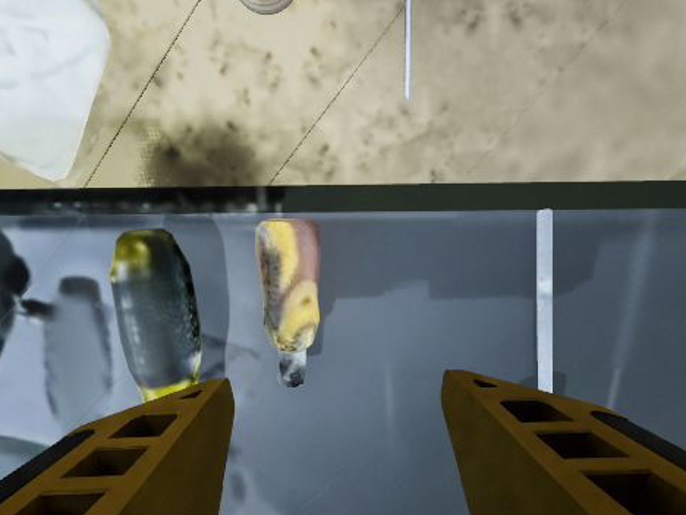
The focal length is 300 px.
Do you know how wide the stubby red yellow screwdriver at (277,248) is? Measure in cm. Tell me briefly.
roughly 2.5cm

How far into the scene is the black yellow handled screwdriver at (159,326), counting from the camera? Measure in cm. Tell me briefly.
13.3cm or so.

